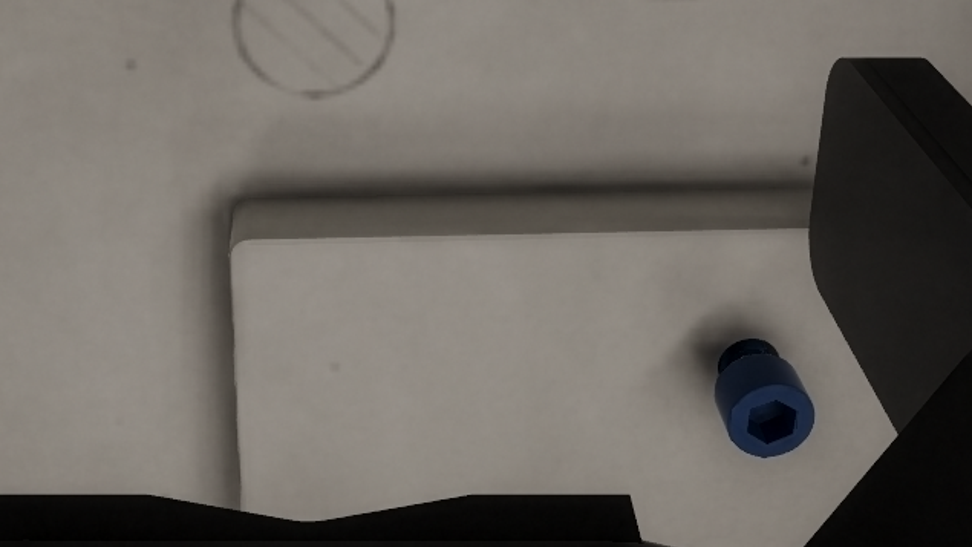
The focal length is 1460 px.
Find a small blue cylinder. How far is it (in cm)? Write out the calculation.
Position in the image: (776, 425)
Edges: (733, 344), (787, 451)
Size in the image = √((787 - 733)² + (451 - 344)²) = 120 px
Actual size ≈ 1.7 cm
Depth = focal length × actual size / size in the image = 1460 × 1.7 / 120 = 20.7 cm
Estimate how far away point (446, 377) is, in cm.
21.4
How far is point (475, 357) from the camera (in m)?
0.213
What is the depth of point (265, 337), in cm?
21.0
